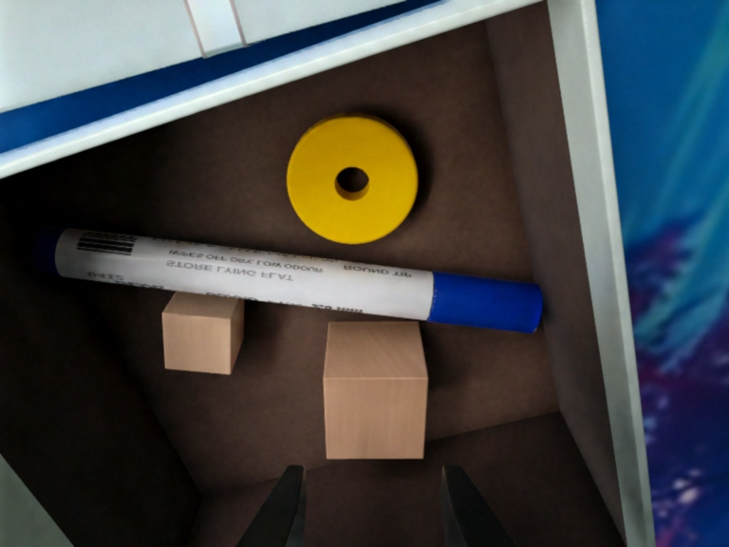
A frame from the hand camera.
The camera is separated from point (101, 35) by 11.4 cm.
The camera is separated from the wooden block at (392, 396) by 15.5 cm.
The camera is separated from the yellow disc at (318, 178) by 15.0 cm.
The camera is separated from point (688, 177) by 16.0 cm.
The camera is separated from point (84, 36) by 11.4 cm.
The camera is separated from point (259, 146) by 15.4 cm.
